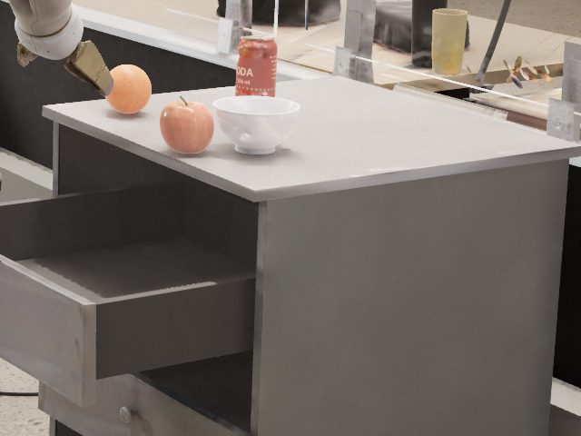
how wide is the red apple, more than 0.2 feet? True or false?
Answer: True
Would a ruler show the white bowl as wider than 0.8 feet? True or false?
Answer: False
